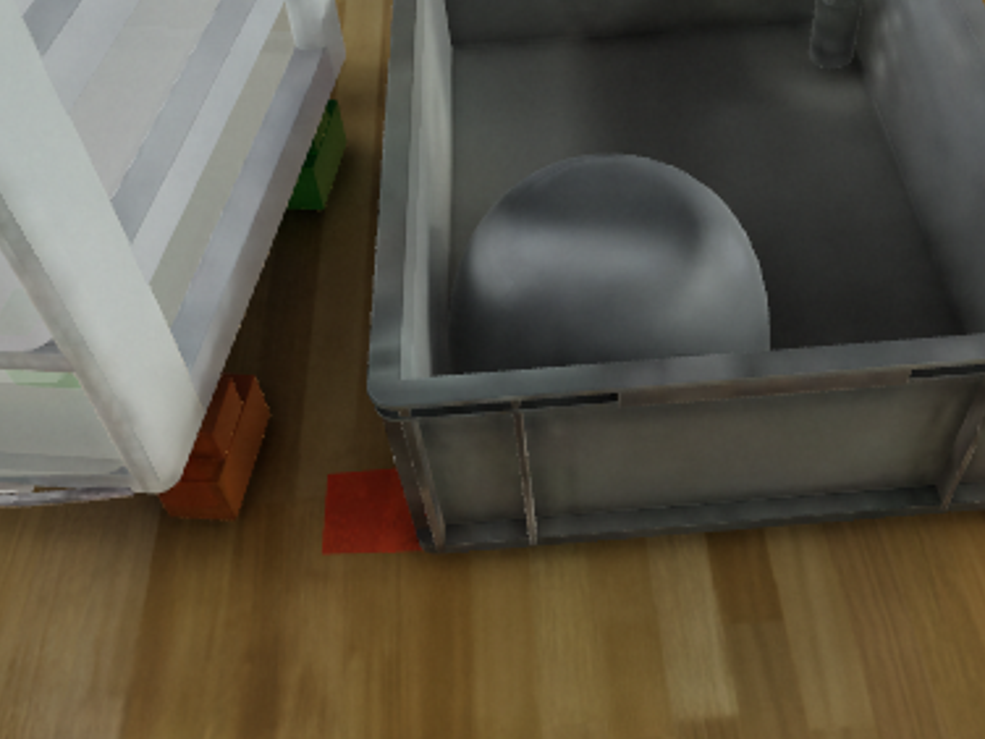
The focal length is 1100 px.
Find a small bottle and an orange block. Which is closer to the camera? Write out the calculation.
Small bottle: pixel (844, 27), depth ≈ 66.7 cm
Orange block: pixel (237, 446), depth ≈ 50.6 cm
Comparison: 50.6 < 66.7
Closer to the camera: orange block
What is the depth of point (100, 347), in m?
0.392
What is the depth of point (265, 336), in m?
0.583
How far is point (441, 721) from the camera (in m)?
0.447
